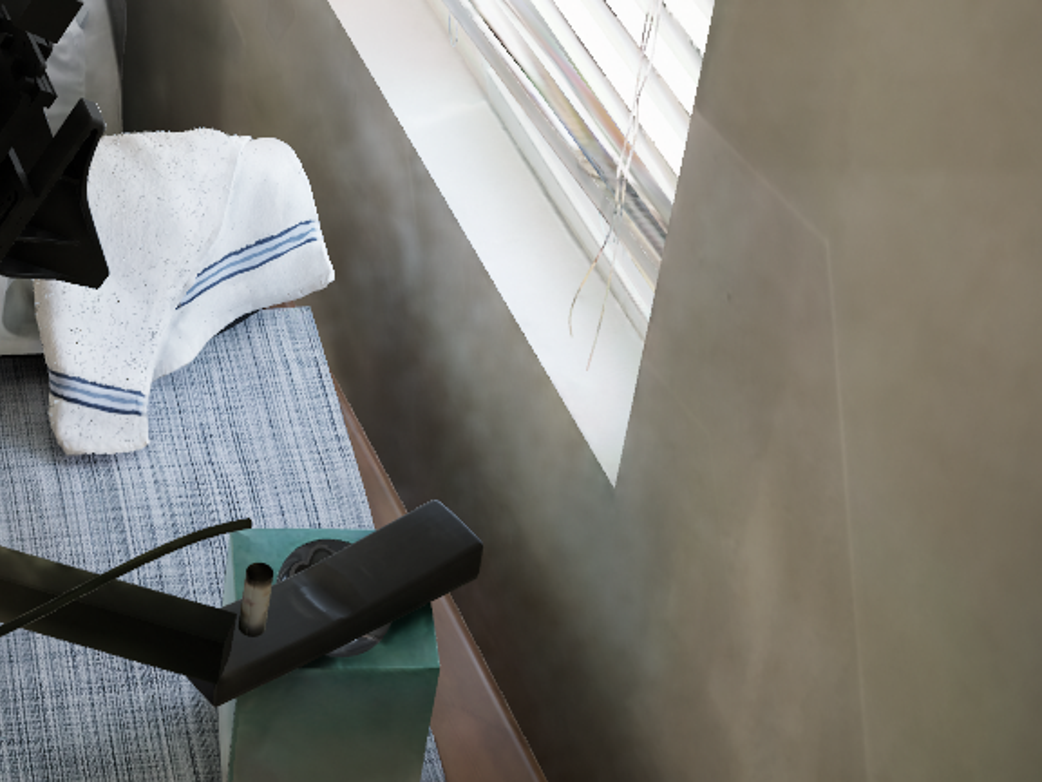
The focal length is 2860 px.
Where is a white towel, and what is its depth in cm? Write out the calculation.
Pixel: (243, 241)
Edges: (34, 304), (330, 265)
Size in the image = sqrt((330 - 34)^2 + (304 - 265)^2) = 299 px
Real size ≈ 21.1 cm
Depth = focal length * real size / size in the image = 2860 * 21.1 / 299 = 201.8 cm
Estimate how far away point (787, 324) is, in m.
1.481
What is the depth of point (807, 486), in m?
1.487
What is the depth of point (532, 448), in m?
1.852
